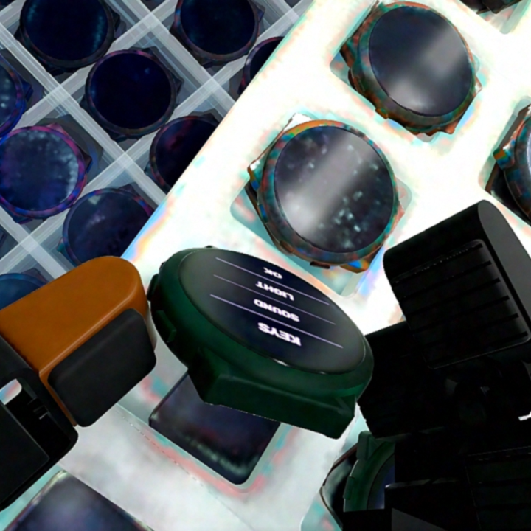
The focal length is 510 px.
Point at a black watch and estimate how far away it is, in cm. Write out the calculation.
Pixel: (329, 216)
Edge pixels: (263, 152), (389, 235)
Apparent span = sqrt((389 - 263)^2 + (235 - 152)^2) = 151 px
True span ≈ 5.5 cm
Depth = focal length * true span / apparent span = 510 * 5.5 / 151 = 18.6 cm
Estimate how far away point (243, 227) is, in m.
0.175
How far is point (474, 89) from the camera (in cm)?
21.1
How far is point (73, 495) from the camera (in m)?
0.150
